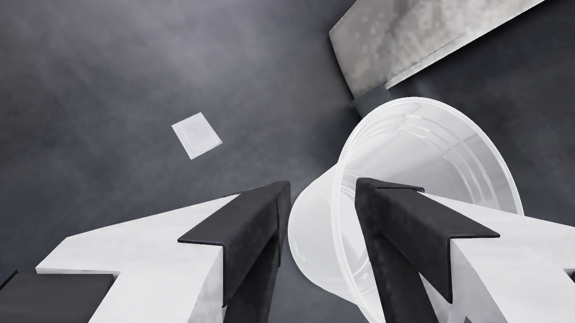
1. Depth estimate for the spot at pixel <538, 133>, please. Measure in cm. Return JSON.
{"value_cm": 17.4}
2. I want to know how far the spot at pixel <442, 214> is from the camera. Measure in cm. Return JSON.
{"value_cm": 7.5}
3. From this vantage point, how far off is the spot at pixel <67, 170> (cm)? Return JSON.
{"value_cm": 16.1}
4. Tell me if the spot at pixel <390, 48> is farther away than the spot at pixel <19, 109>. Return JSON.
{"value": true}
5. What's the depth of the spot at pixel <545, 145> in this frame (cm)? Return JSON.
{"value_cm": 17.4}
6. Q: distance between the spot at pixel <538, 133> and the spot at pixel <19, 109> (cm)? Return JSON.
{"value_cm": 21.6}
